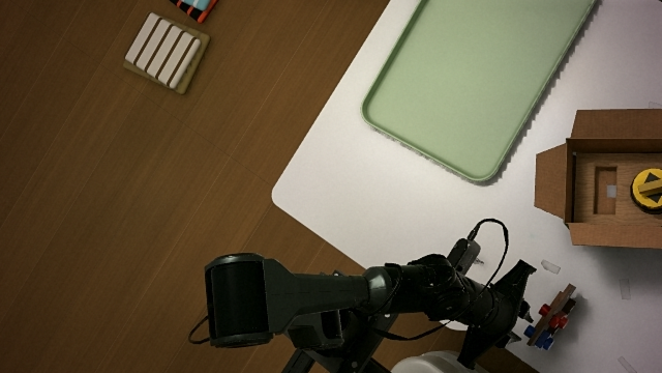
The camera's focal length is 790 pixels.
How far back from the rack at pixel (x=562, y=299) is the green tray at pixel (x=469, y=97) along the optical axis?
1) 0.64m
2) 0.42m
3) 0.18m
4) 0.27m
3) 0.18m
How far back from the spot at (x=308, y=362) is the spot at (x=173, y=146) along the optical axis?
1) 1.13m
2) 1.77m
1) 1.13m
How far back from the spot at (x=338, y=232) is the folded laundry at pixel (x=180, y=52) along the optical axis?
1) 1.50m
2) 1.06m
2) 1.06m
